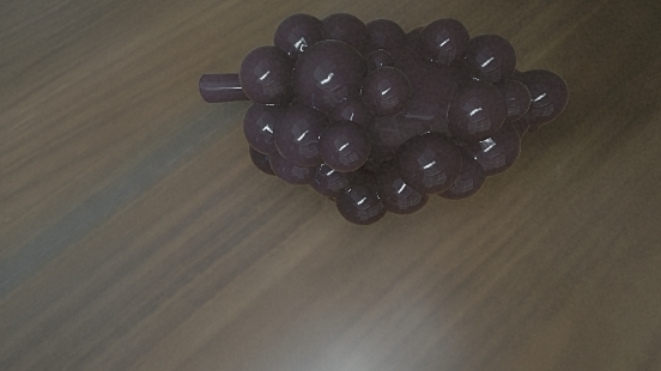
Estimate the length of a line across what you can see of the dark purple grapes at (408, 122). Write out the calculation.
Physical size ≈ 7.9 cm
Edge pixels: (329, 15), (464, 198)
Apparent size = sqrt((464 - 329)^2 + (198 - 15)^2) = 227 px
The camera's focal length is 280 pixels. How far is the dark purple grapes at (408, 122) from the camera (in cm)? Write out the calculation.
Depth = focal length * physical size / apparent size = 280 * 7.9 / 227 = 9.7 cm
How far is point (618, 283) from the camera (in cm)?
11.4
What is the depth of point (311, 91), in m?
0.087
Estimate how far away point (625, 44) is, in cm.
14.9
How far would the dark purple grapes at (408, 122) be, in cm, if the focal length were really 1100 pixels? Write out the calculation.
Depth = focal length * physical size / apparent size = 1100 * 7.9 / 227 = 38.3 cm
